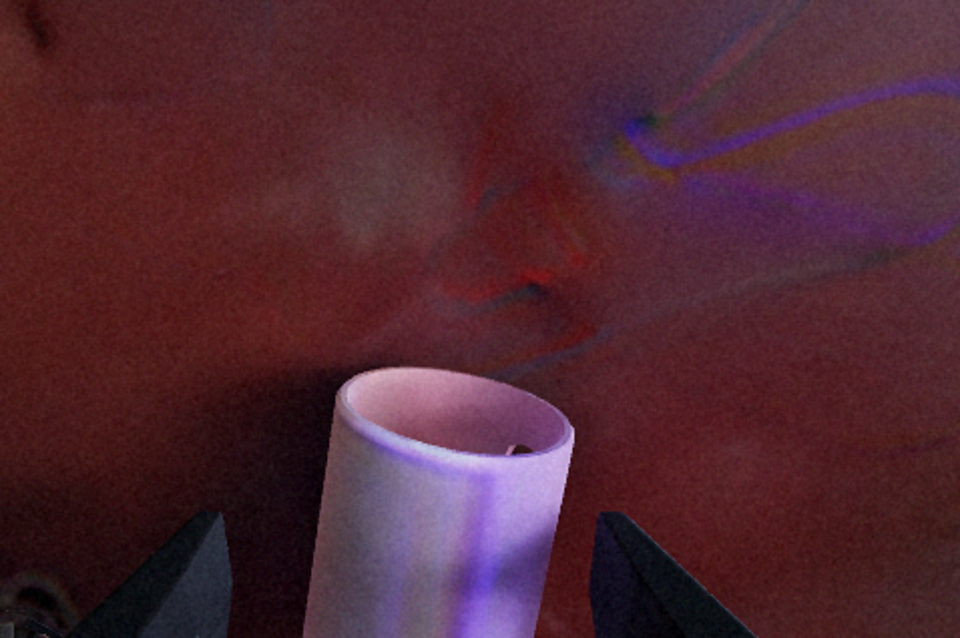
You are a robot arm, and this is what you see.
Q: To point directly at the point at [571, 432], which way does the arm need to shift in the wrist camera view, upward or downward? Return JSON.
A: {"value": "up"}
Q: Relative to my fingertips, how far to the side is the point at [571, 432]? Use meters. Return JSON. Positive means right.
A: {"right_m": 0.020}
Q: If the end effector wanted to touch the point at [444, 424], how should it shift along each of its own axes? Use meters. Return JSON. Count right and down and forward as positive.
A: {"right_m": 0.005, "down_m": -0.003, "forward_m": 0.021}
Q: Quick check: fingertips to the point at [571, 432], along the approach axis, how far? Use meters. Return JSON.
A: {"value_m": 0.007}
